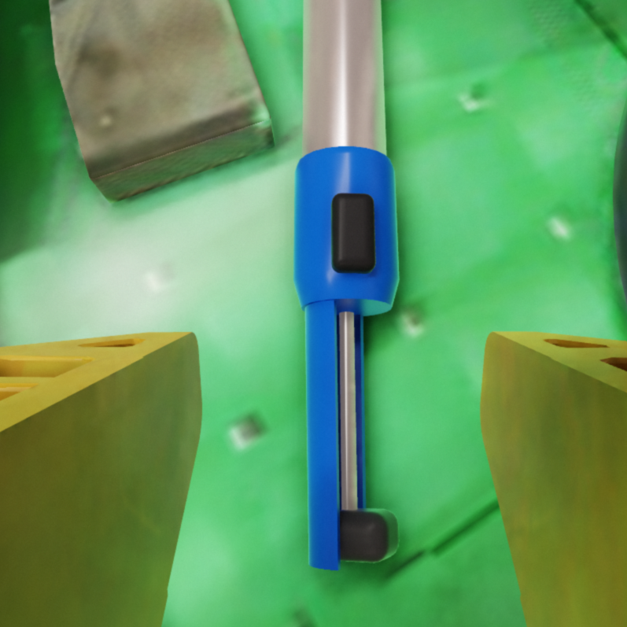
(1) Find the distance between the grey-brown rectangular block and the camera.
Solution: ~166 mm
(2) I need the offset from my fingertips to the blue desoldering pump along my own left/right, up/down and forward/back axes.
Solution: left 0 mm; up 0 mm; forward 59 mm
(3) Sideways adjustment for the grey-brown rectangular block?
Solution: left 51 mm
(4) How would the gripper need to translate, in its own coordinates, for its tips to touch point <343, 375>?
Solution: right 2 mm; down 32 mm; forward 49 mm
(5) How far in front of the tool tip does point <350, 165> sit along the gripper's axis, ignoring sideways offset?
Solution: ~69 mm
